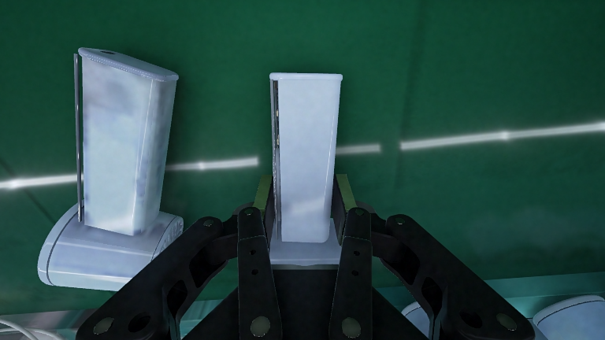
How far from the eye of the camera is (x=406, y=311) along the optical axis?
20.4 centimetres

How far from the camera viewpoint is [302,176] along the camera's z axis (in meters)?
0.13

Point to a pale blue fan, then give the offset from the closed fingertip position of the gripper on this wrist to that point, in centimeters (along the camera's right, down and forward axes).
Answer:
[112, 139], offset (-10.0, -2.8, -4.3)

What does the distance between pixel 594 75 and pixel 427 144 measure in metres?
0.10

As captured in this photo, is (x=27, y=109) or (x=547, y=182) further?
(x=547, y=182)

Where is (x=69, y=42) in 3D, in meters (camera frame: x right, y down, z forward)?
(-0.129, -0.071, 0.124)

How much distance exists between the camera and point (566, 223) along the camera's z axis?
19.5 centimetres

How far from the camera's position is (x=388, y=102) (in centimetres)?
14.2

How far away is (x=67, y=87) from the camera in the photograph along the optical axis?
0.444ft

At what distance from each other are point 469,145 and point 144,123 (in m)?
0.20

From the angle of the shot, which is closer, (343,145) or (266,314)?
(266,314)

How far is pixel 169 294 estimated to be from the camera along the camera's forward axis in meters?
0.10

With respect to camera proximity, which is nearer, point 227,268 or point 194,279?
point 194,279

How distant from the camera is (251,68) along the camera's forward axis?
131 millimetres

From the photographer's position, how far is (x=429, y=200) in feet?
0.59

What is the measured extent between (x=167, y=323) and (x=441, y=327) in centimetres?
9.1

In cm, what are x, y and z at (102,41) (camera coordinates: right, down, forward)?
(-11.1, -7.1, 12.4)

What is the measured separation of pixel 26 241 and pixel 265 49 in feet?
0.88
